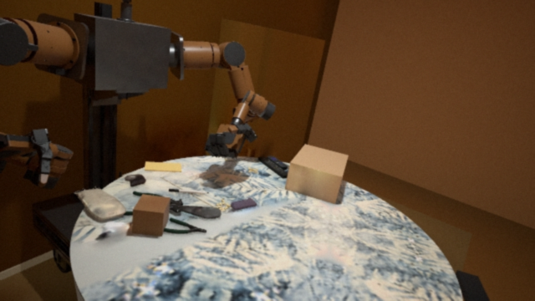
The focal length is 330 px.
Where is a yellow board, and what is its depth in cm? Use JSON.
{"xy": [168, 166], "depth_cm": 139.0}
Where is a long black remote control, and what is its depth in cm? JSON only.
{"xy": [282, 174], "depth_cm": 149.7}
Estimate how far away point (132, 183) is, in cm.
118.4
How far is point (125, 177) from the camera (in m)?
1.220
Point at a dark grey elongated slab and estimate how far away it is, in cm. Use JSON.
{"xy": [195, 210], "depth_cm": 108.5}
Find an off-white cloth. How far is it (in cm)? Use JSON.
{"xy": [104, 209], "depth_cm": 97.9}
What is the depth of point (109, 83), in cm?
131.0
